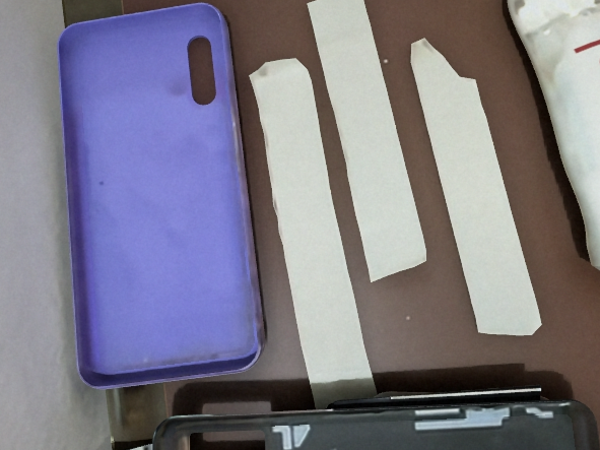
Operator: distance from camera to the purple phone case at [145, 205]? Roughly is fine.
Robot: About 16 cm.
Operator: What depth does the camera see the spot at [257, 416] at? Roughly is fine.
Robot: About 13 cm.
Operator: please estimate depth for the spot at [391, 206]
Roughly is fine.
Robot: About 15 cm.
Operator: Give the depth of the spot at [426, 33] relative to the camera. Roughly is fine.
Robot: About 16 cm.
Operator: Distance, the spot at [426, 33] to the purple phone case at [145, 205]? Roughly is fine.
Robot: About 15 cm.
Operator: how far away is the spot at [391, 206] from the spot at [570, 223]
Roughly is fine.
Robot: About 8 cm.
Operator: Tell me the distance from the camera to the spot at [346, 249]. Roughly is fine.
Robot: About 15 cm.
